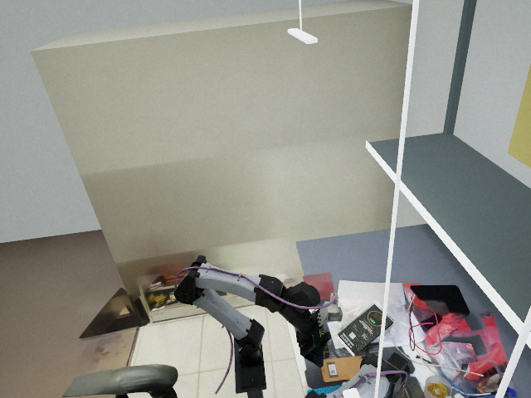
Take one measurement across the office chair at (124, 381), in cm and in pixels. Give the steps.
Physical size ~ 40.3 cm
Opposite edges: (73, 381), (176, 381)
Size in pixels = 176 - 73 = 103 px
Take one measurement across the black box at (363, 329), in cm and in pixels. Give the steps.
Physical size ~ 9.1 cm
Opposite edges: (355, 319), (372, 340)
Size in pixels = sqrt((372 - 355)**2 + (340 - 319)**2) = 27 px
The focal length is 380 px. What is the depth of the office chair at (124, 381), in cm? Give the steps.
Depth = focal length * physical size / size in pixels = 380 * 40.3 / 103 = 148.7 cm
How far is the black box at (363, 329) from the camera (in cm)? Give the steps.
Depth = focal length * physical size / size in pixels = 380 * 9.1 / 27 = 128.1 cm
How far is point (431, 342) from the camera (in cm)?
119.8
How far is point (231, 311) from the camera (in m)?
1.155
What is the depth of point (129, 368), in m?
1.427
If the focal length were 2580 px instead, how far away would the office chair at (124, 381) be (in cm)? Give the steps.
Depth = focal length * physical size / size in pixels = 2580 * 40.3 / 103 = 1009.5 cm
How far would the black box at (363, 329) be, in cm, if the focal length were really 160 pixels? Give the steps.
Depth = focal length * physical size / size in pixels = 160 * 9.1 / 27 = 53.9 cm
